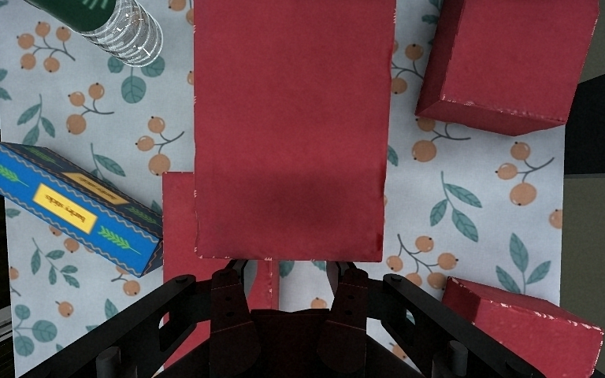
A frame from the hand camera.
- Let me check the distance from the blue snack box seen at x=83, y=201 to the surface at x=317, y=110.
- A straight line from the blue snack box seen at x=83, y=201 to the surface at x=317, y=110 would be 26.9 cm long.
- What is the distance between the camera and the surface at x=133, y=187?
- The surface at x=133, y=187 lies at roughly 25.9 cm from the camera.
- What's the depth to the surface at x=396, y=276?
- The depth of the surface at x=396, y=276 is 10.0 cm.
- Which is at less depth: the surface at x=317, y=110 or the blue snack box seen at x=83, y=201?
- Comparing the surface at x=317, y=110 and the blue snack box seen at x=83, y=201, the smaller distance from the camera belongs to the surface at x=317, y=110.
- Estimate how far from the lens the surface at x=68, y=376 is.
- The camera sees the surface at x=68, y=376 at a depth of 5.1 cm.
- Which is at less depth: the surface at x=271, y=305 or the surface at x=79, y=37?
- Between the surface at x=271, y=305 and the surface at x=79, y=37, the one more in the foreground is the surface at x=271, y=305.
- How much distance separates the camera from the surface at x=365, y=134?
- Looking through the camera, the surface at x=365, y=134 is about 11.6 cm away.
